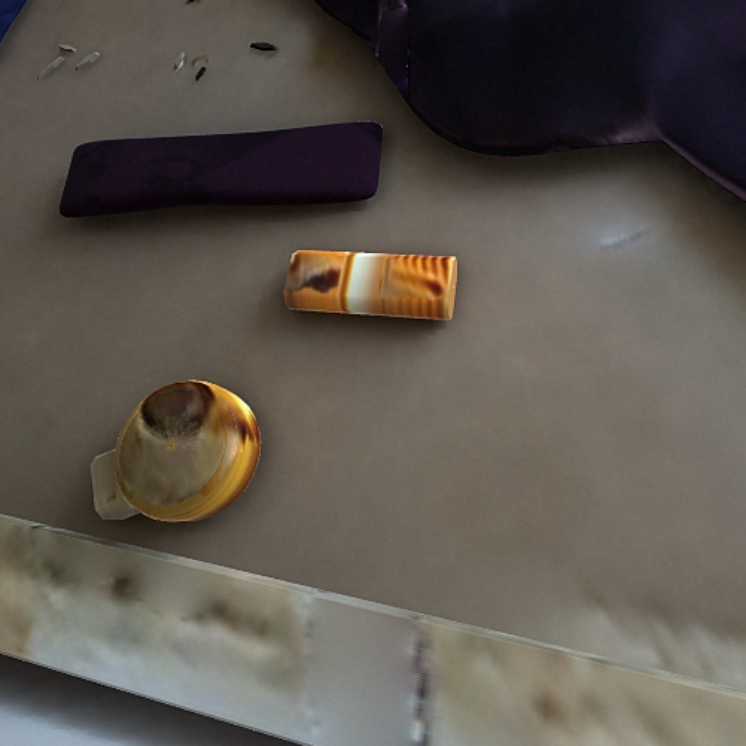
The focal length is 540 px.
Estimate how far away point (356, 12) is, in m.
0.395
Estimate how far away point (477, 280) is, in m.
0.323
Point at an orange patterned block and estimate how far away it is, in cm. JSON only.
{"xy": [402, 280], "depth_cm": 30.7}
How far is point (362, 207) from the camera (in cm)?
35.6
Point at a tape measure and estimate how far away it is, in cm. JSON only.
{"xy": [164, 460], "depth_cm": 27.7}
